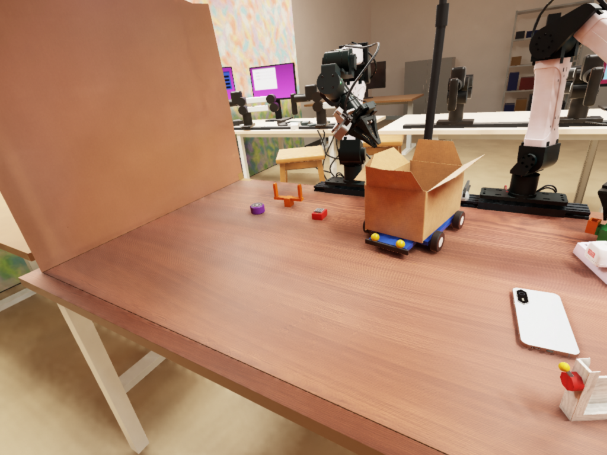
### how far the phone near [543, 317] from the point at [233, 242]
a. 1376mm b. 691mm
b

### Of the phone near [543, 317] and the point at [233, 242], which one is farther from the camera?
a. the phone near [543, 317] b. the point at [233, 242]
b

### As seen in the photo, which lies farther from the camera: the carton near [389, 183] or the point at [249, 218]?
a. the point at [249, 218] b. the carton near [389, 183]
a

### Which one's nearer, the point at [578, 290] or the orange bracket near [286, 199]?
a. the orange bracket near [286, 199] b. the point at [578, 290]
b

